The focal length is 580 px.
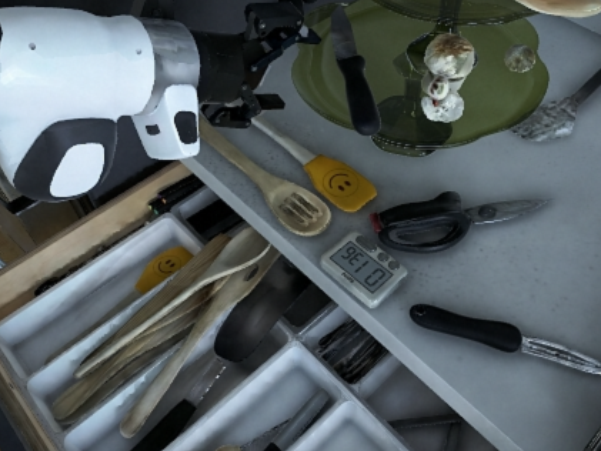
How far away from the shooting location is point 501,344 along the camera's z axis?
57.3 centimetres

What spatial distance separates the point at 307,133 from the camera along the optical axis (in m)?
0.788

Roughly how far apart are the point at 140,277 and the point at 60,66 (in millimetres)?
441

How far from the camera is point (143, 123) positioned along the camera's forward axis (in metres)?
0.555

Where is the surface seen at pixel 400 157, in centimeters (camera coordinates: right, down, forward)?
(13.1, -8.9, 75.3)

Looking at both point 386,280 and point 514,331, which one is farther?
point 386,280

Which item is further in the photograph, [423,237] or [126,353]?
[126,353]

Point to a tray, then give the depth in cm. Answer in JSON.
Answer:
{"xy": [406, 394], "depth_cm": 72.5}

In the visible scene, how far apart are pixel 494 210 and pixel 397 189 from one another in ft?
0.395

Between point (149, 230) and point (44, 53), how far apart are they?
43.5 centimetres

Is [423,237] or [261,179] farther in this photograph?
[261,179]

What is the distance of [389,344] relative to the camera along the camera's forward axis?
62.4 cm

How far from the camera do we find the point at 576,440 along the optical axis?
531 mm

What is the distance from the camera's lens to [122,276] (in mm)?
854

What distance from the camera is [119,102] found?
1.647ft

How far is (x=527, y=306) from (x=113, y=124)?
45.4 cm

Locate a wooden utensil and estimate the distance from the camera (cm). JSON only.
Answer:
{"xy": [72, 403], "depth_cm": 72.4}

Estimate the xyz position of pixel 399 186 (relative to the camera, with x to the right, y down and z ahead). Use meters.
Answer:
(0.124, -0.050, 0.724)

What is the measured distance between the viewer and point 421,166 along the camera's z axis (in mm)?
742
